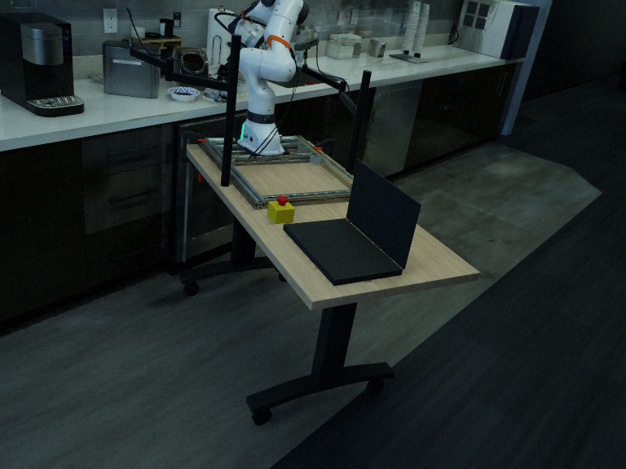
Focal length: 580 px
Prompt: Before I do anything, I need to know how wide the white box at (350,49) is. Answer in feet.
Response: Approx. 0.6 ft.

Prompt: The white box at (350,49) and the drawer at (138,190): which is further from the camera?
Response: The white box.

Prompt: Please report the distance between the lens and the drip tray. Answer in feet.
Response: Approx. 7.6 ft.

